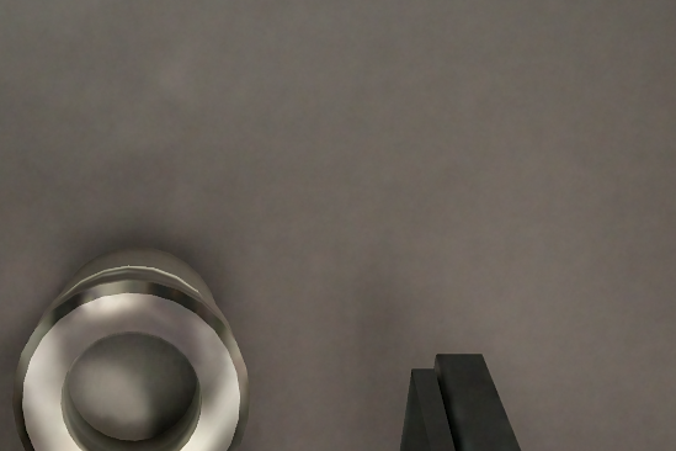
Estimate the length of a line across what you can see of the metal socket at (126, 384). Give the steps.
Actual size: about 2.1 cm
Endpoints: (16, 429), (235, 341)
Size in pixels = sqrt((235 - 16)^2 + (429 - 341)^2) = 236 px
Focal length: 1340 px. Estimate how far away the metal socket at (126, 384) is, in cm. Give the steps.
Distance = focal length * actual size / size in pixels = 1340 * 2.1 / 236 = 11.9 cm
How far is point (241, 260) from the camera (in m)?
0.17
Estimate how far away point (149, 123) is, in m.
0.16
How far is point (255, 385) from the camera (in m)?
0.17
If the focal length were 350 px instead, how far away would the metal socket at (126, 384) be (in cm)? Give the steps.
Distance = focal length * actual size / size in pixels = 350 * 2.1 / 236 = 3.1 cm
